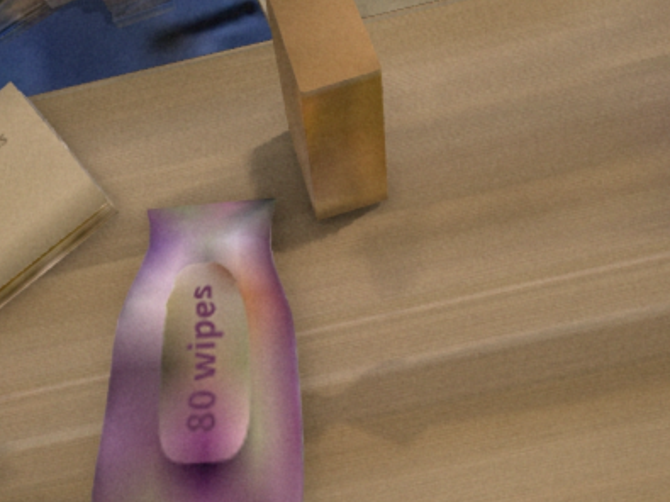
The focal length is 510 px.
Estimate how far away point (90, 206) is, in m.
0.383
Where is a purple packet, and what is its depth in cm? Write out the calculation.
Position in the image: (187, 316)
Edge pixels: (108, 378), (299, 378)
Span in the image = 299 - 108 = 191 px
True span: about 11.3 cm
Distance from the camera = focal length * true span / span in the image = 510 * 11.3 / 191 = 30.2 cm
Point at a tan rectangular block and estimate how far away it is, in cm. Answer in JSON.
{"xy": [316, 60], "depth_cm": 24.1}
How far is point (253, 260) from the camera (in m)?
0.319
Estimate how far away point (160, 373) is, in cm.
29.7
